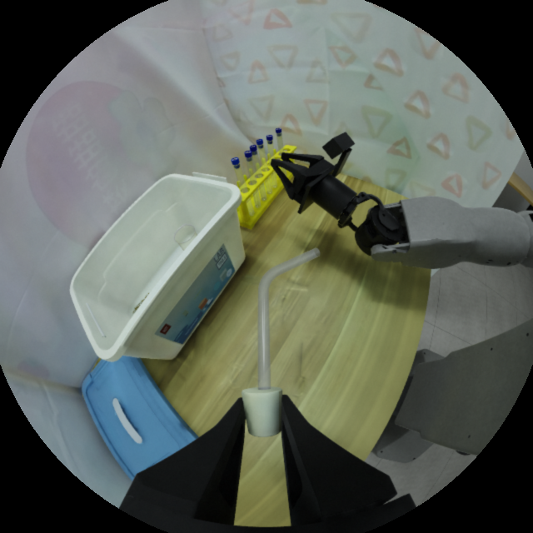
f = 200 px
how far from the white plastic storage box at pixel (105, 311) are the gripper tips right now
Answer in millimetres.
Answer: 379 mm
